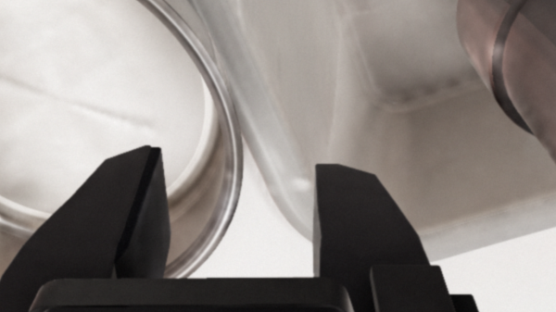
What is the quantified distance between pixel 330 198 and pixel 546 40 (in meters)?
0.06

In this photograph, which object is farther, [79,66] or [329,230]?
[79,66]

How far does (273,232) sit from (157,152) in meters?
0.08

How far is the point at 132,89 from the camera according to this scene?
163 mm

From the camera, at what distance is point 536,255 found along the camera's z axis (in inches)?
7.60

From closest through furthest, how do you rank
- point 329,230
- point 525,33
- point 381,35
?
1. point 525,33
2. point 329,230
3. point 381,35

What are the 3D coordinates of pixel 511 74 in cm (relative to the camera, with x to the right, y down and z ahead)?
(2.4, -0.8, 6.4)

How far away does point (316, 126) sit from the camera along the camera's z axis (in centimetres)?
18.8

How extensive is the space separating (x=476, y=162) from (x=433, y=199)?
2.0 centimetres

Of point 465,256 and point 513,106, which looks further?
point 465,256

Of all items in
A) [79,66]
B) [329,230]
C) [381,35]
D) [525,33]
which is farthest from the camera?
[381,35]

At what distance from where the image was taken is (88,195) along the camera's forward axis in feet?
0.35

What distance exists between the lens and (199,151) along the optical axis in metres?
0.17

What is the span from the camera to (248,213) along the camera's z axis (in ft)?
0.61

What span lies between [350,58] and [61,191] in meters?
0.11

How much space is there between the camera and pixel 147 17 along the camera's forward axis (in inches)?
6.04

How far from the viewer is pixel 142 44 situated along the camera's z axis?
0.16m

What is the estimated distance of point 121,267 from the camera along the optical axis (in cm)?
9.2

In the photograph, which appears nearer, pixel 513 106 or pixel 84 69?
pixel 513 106

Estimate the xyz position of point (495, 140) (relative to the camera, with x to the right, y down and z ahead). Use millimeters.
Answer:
(71, -5, 204)

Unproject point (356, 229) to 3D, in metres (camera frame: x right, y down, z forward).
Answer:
(0.012, 0.012, 0.100)
